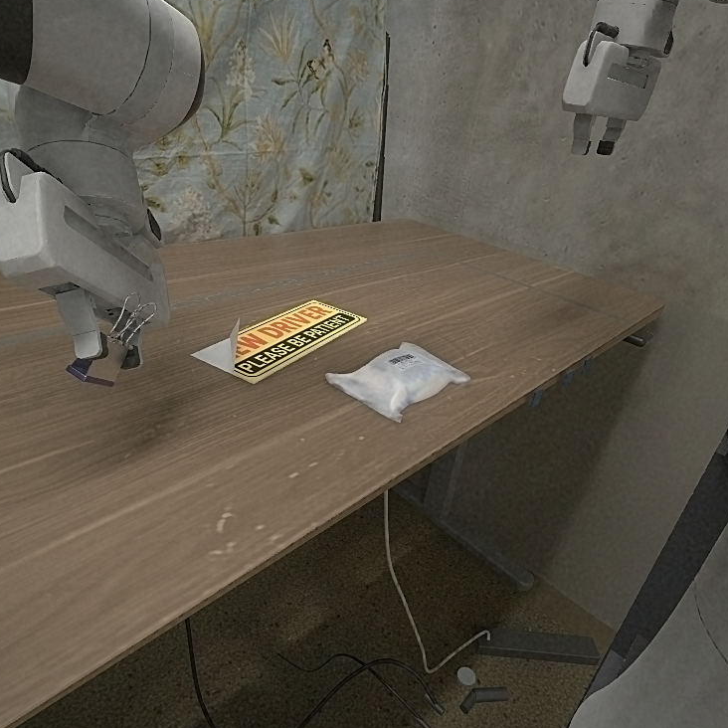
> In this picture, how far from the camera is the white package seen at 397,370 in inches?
25.0 in.
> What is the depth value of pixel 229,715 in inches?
45.4 in.
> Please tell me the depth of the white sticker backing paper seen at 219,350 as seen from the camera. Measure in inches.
27.0 in.
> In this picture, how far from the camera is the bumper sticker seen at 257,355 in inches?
26.8 in.
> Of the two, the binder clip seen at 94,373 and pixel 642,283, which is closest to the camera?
The binder clip seen at 94,373.
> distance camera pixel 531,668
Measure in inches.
52.4 in.
